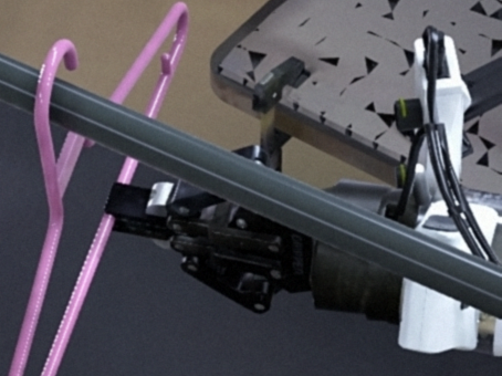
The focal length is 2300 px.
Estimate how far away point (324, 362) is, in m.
2.002
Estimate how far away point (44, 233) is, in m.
2.128
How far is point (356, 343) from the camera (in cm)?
201.5
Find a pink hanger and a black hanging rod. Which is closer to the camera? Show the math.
Pink hanger: pixel (69, 156), depth: about 119.9 cm
Black hanging rod: pixel (316, 213), depth: about 108.6 cm
Compare the depths: 108.6 < 119.9
Answer: black hanging rod
